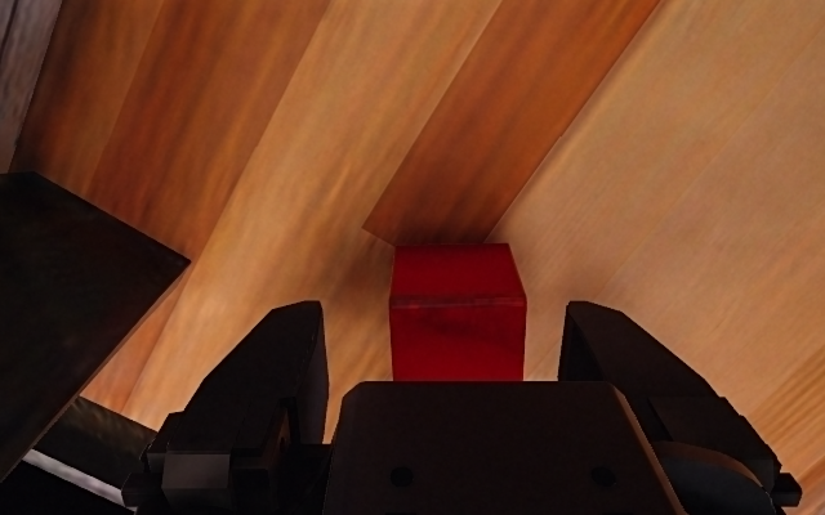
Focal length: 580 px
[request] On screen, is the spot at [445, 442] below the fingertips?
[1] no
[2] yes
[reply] [2] yes
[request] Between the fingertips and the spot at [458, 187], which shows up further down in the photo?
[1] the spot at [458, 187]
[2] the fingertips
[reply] [2] the fingertips
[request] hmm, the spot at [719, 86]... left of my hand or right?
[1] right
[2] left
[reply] [1] right
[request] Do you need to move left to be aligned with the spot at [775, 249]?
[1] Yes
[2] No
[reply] [2] No
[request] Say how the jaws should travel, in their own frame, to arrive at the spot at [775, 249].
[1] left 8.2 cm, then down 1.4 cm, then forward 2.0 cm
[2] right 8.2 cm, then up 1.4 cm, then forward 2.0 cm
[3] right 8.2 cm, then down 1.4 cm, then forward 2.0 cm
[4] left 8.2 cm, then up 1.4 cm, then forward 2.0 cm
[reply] [2] right 8.2 cm, then up 1.4 cm, then forward 2.0 cm
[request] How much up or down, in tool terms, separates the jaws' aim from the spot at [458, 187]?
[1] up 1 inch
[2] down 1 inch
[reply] [1] up 1 inch
